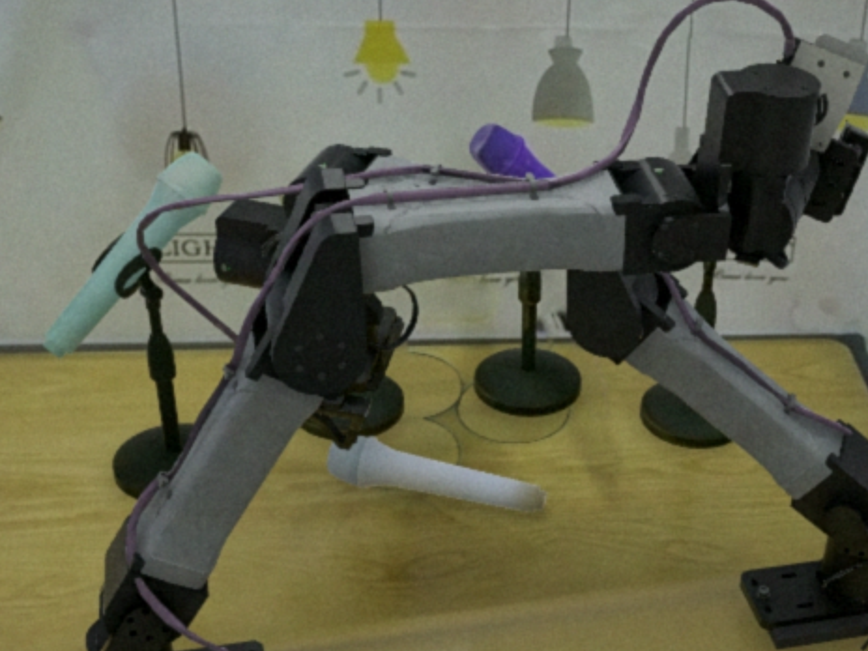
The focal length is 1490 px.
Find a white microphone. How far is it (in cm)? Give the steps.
Location: (382, 468)
Endpoints: (327, 456), (540, 487)
Size in the image = √((540 - 327)² + (487 - 456)²) = 215 px
Real size ≈ 20.6 cm
Depth = focal length × real size / size in the image = 1490 × 20.6 / 215 = 142.8 cm
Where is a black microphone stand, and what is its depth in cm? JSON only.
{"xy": [159, 442], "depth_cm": 145.6}
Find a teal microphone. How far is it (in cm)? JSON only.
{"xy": [201, 180], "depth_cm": 129.8}
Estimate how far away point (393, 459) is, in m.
1.438
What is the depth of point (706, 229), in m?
1.021
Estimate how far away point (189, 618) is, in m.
1.115
